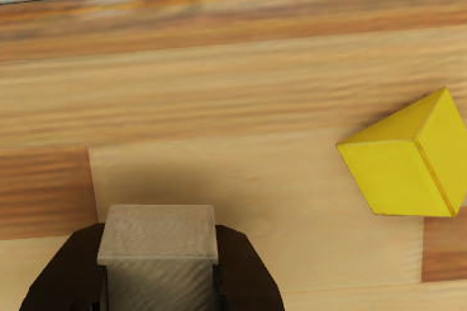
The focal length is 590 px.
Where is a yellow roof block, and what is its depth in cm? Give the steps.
Position in the image: (420, 149)
Opposite edges: (390, 115), (445, 217)
Span in pixels = √((445 - 390)² + (217 - 115)²) = 116 px
Physical span ≈ 3.4 cm
Distance from the camera = focal length × physical span / span in pixels = 590 × 3.4 / 116 = 17.3 cm
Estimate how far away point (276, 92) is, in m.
0.182
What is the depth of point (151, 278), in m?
0.146
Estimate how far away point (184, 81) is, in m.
0.181
